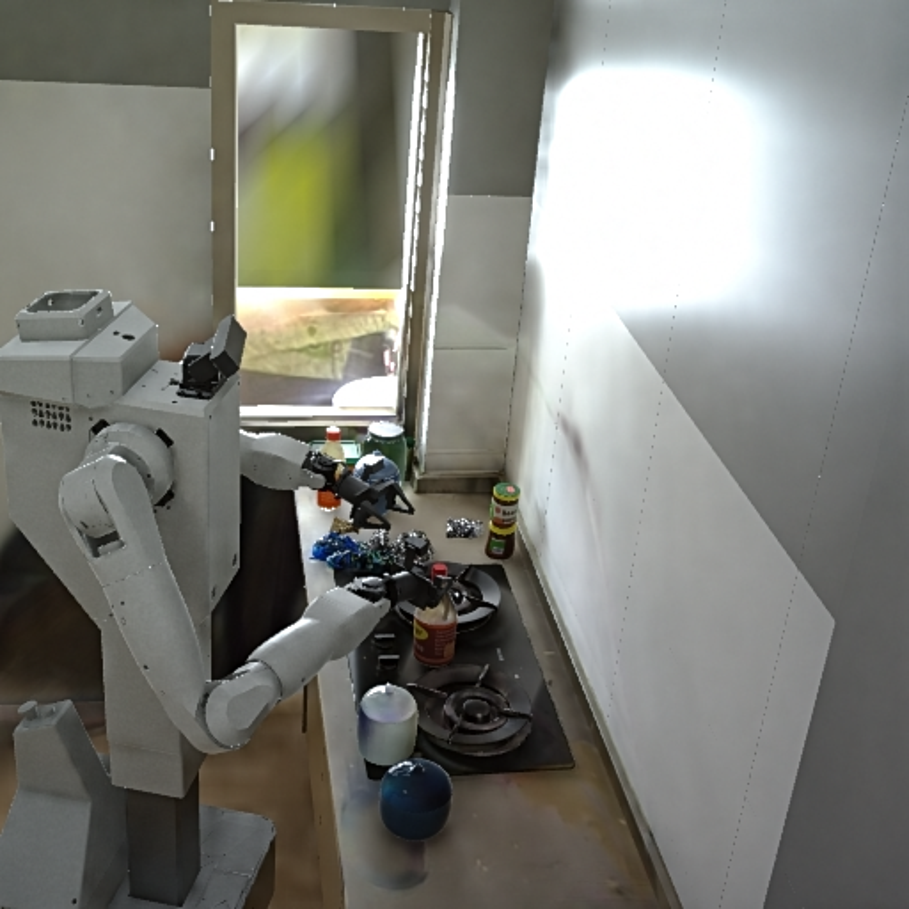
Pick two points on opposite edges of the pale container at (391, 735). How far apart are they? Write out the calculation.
Physical size ≈ 11.0 cm
Endpoints: (357, 735), (414, 735)
Size in pixels = 414 - 357 = 57 px
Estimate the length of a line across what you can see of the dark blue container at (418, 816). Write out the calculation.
Physical size ≈ 12.1 cm
Endpoints: (379, 814), (447, 819)
Size in pixels = √((447 - 379)² + (819 - 814)²) = 68 px
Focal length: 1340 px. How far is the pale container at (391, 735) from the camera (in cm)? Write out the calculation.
Depth = focal length × physical size / size in pixels = 1340 × 11.0 / 57 = 258.6 cm
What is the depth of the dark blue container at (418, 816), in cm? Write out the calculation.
Depth = focal length × physical size / size in pixels = 1340 × 12.1 / 68 = 238.4 cm
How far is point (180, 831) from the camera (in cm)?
279.2
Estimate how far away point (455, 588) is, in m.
3.088
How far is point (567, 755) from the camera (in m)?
2.635
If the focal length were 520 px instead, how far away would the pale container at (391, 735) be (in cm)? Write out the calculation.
Depth = focal length × physical size / size in pixels = 520 × 11.0 / 57 = 100.4 cm
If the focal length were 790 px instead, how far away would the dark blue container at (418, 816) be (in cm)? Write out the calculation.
Depth = focal length × physical size / size in pixels = 790 × 12.1 / 68 = 140.6 cm
